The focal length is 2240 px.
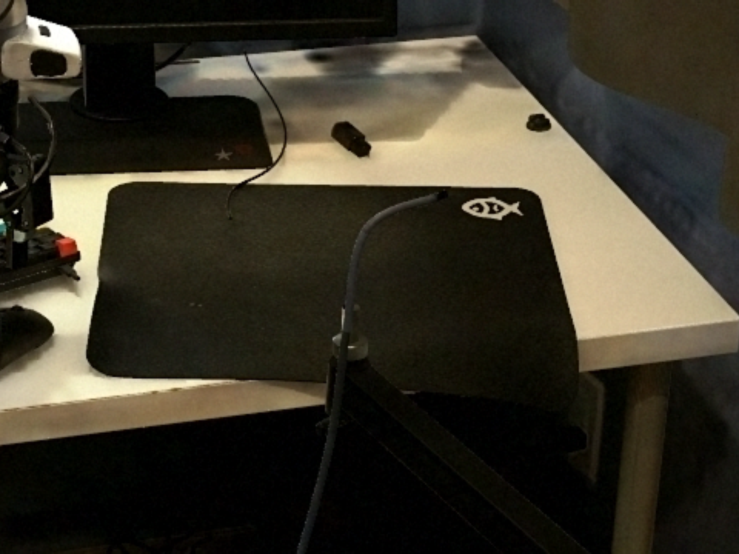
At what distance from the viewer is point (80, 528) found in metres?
2.927

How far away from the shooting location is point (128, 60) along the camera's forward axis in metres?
2.421

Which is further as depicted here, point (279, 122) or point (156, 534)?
point (156, 534)

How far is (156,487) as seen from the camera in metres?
2.933

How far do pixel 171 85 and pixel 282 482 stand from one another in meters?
0.475

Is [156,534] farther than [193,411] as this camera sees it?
Yes

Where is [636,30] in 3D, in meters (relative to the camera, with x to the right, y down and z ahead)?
(0.265, -0.245, 2.222)

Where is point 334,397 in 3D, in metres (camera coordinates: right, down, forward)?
(-0.017, 0.060, 1.117)

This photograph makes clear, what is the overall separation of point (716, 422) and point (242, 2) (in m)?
0.672

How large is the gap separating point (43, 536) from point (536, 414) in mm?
667

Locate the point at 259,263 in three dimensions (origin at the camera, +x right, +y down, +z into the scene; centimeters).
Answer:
(-10.7, -1.3, 217.3)

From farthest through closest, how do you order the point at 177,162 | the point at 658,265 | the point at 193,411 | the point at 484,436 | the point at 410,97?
the point at 484,436, the point at 410,97, the point at 177,162, the point at 658,265, the point at 193,411

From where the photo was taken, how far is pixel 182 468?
9.622 feet

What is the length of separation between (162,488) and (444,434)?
1884mm

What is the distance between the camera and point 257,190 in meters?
2.322

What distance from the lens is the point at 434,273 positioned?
2.170 m

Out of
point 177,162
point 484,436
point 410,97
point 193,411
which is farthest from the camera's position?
point 484,436

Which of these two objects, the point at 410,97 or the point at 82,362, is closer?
the point at 82,362

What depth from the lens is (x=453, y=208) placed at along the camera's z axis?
2.300 metres

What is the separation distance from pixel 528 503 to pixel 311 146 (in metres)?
1.422

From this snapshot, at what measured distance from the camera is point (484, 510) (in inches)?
40.97

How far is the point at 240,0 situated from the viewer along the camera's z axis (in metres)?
2.327

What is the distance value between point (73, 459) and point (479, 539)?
2.399 feet
